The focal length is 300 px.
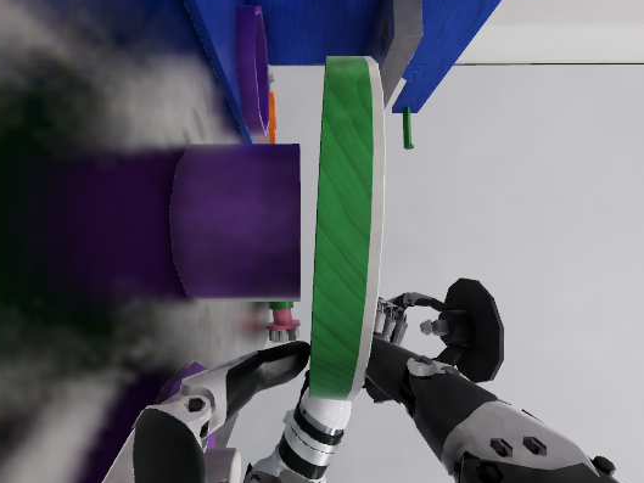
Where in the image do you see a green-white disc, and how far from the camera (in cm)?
(332,368), 8.4 cm

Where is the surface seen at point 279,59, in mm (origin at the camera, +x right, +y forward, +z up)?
(-42, 274, 169)

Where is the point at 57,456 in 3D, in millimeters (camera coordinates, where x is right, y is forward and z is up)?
(-51, 53, -42)

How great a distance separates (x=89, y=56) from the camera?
63 millimetres

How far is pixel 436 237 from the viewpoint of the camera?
2.906 feet

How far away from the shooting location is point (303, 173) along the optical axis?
0.87 metres

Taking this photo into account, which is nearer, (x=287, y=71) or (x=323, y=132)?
(x=323, y=132)

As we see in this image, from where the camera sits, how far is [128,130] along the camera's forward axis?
0.253 ft

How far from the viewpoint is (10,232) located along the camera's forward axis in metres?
0.04

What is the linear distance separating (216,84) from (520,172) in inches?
39.29

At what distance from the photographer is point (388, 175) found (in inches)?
35.14

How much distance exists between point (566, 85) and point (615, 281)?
1.947 ft

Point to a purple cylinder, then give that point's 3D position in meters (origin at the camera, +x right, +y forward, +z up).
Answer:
[235, 215], at (-0.031, 0.102, 0.009)

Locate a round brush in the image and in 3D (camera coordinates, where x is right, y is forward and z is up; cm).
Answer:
(281, 323), at (-5.4, 37.5, -10.5)

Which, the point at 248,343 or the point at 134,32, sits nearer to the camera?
the point at 134,32

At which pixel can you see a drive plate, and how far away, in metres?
(482, 353), 0.263 metres

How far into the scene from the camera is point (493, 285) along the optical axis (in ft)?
2.90

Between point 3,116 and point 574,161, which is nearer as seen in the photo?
point 3,116

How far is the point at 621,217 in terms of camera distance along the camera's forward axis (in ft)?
3.06

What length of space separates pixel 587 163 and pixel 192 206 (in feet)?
3.91

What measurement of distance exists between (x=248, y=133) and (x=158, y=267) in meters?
0.17
